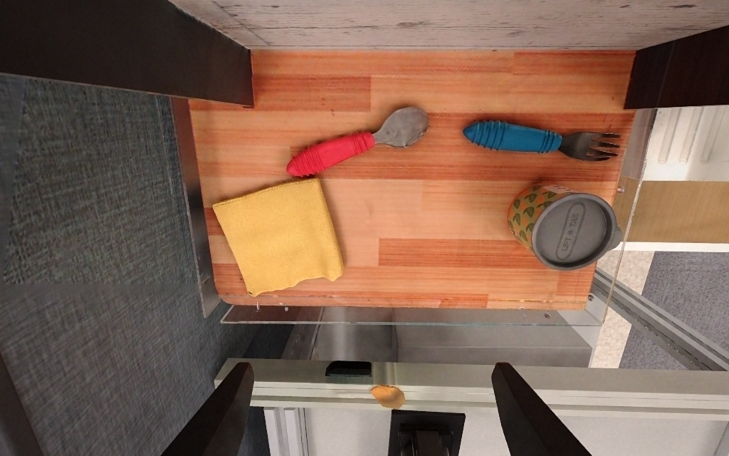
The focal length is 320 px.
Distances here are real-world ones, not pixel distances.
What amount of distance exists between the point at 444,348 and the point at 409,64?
483 mm

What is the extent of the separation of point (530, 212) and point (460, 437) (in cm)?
30.2

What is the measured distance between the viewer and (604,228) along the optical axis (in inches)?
10.42

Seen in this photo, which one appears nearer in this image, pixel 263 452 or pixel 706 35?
pixel 706 35

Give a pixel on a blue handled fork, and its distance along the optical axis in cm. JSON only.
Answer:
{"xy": [529, 138], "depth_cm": 27.7}

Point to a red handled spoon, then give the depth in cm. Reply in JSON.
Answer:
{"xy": [406, 125], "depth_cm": 28.0}

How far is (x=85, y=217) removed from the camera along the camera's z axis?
0.730 ft

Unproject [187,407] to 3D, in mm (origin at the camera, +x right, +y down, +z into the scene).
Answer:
(-193, 195, 350)

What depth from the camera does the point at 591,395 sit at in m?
0.380

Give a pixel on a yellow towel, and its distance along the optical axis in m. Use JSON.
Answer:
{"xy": [283, 221], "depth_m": 0.314}

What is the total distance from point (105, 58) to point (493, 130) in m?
0.263

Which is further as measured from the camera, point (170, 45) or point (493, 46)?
point (493, 46)

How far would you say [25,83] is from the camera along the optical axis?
0.601 ft

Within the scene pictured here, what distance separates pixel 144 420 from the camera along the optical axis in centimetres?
28.4

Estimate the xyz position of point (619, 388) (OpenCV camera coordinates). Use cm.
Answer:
(30.2, 19.1, 38.2)

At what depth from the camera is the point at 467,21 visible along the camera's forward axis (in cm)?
19.6

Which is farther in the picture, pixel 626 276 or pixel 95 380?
pixel 626 276

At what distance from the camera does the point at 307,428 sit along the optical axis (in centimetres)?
46.4

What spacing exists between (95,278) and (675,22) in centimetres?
41.6

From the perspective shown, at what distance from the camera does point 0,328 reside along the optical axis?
17.2cm
